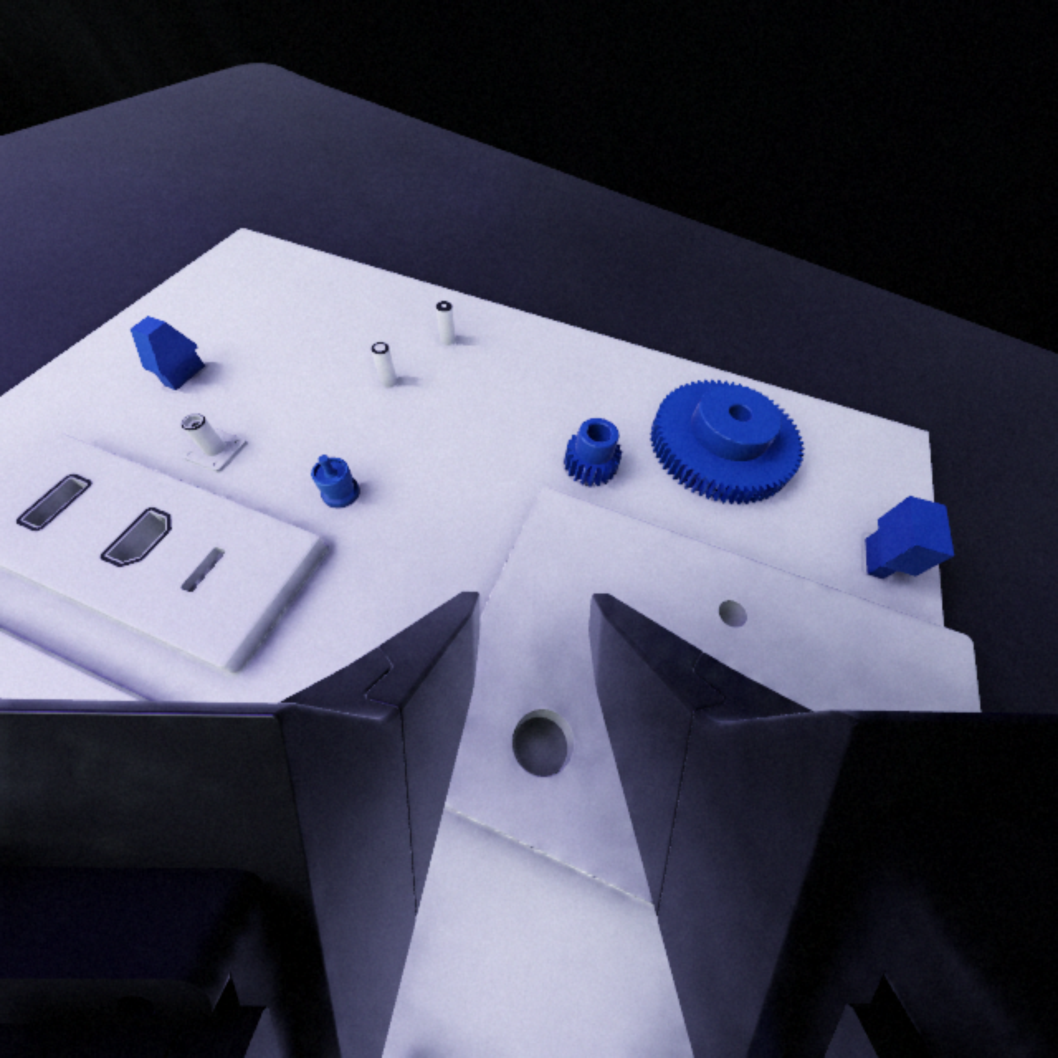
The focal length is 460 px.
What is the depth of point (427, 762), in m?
0.067
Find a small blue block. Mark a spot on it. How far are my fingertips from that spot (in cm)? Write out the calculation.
Where the fingertips would meet: pixel (534, 615), depth ≈ 10.8 cm
Small blue block: pixel (181, 354), depth ≈ 19.8 cm
Forward = object depth − fingertip depth = 19.8 − 10.8 = 9.0 cm
Right of the fingertips ≈ -15.1 cm
Down from the fingertips ≈ -9.5 cm
Distance = √(forward² + right² + down²) = √(9.0² + (-15.1)² + (-9.5)²) = 20.0 cm
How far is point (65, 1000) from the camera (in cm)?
3.0
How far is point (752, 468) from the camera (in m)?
0.185
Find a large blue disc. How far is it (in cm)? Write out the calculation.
Position in the image: (703, 430)
Edge pixels: (656, 412), (796, 472)
Apparent size = √((796 − 656)² + (472 − 412)²) = 152 px
Actual size ≈ 6.1 cm
Distance from the camera = focal length × actual size ÷ apparent size = 460 × 6.1 ÷ 152 = 18.5 cm
